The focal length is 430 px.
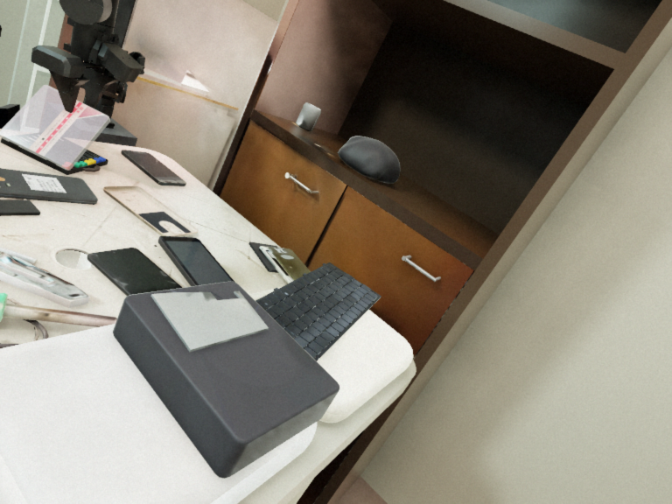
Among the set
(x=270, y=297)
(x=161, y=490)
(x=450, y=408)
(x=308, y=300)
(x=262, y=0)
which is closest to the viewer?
(x=161, y=490)

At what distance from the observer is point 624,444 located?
101.4 centimetres

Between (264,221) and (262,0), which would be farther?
(262,0)

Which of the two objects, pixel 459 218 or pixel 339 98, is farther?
pixel 339 98

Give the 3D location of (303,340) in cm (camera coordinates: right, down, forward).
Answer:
(-4.2, 11.3, 54.6)

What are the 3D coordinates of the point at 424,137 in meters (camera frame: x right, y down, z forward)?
(0.246, -0.317, 1.191)

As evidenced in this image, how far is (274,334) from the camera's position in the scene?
18.01 inches

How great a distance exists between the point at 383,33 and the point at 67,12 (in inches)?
32.94

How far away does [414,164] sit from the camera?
1.213 meters

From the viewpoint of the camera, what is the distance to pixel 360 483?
137.3cm

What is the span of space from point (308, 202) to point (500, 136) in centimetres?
53.2

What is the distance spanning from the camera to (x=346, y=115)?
4.292 feet

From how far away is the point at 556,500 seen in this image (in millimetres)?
1100

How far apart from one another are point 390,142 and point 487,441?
2.884 feet

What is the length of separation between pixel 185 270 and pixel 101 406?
0.300 metres

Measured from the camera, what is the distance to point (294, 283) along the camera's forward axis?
672mm

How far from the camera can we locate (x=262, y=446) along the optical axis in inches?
13.96
